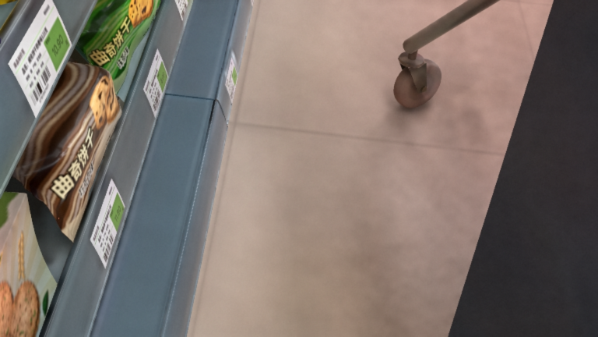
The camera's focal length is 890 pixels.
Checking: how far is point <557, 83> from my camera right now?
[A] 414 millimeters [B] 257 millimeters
[A] 414 millimeters

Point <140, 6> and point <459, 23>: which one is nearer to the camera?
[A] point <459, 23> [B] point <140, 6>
[B] point <140, 6>

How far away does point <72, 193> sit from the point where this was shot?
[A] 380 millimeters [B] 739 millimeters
[B] 739 millimeters

